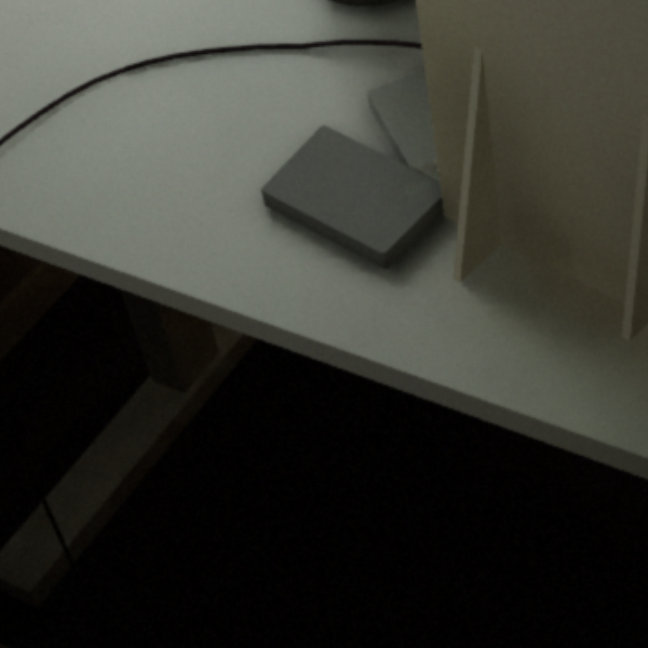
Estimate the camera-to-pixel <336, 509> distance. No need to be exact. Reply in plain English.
The camera sees pixel <336, 509> at a depth of 6 feet.

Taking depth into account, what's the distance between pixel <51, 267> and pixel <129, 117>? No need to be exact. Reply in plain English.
The estimated distance from pixel <129, 117> to pixel <51, 267> is 3 feet.

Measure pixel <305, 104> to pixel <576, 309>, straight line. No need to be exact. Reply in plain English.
The estimated distance from pixel <576, 309> to pixel <305, 104> is 1 foot.

